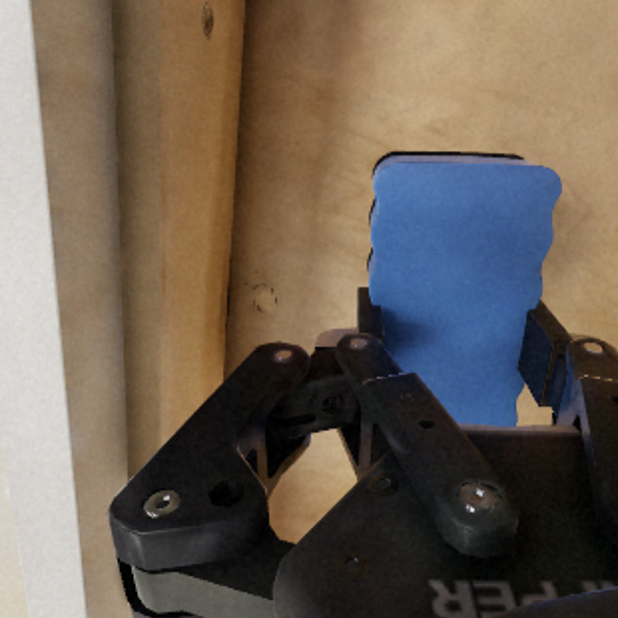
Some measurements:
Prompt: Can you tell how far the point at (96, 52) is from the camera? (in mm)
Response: 124 mm

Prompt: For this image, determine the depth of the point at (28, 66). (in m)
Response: 0.104 m

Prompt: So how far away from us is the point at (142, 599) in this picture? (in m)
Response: 0.085 m

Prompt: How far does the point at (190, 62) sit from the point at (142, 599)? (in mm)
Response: 138 mm

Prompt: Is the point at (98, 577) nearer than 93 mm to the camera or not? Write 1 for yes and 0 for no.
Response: 0

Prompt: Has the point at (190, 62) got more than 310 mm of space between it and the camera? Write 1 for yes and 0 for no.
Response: 0

